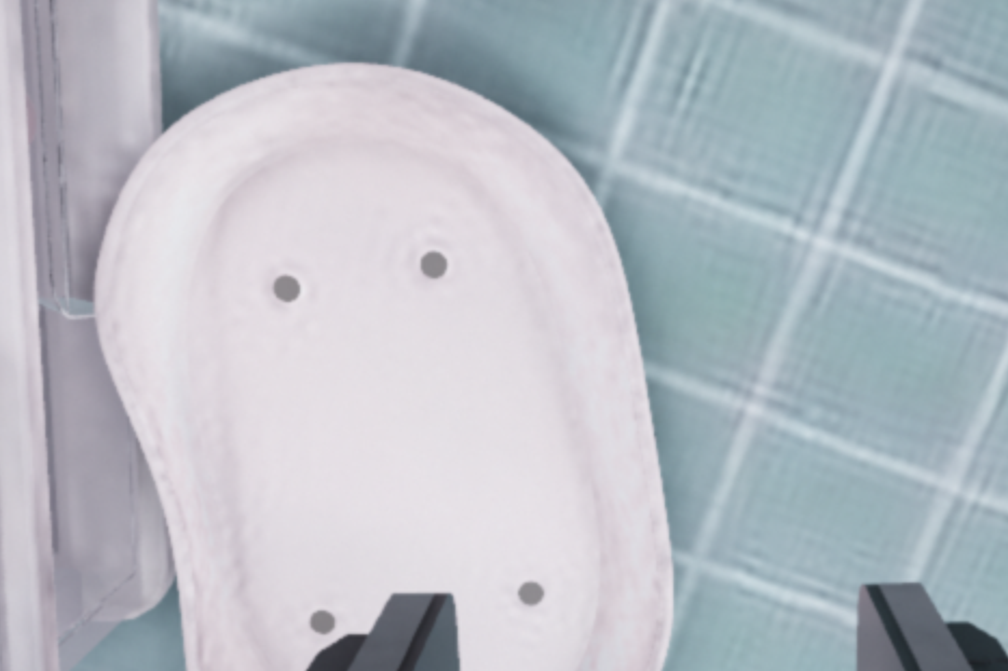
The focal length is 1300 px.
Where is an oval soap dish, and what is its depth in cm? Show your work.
Location: (283, 313)
Opposite edges: (164, 511), (645, 386)
Size in the image = √((645 − 164)² + (511 − 386)²) = 497 px
Actual size ≈ 10.2 cm
Distance = focal length × actual size / size in the image = 1300 × 10.2 / 497 = 26.7 cm
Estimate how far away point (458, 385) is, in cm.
28.2
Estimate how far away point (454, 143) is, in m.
0.261
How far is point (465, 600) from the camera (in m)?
0.294
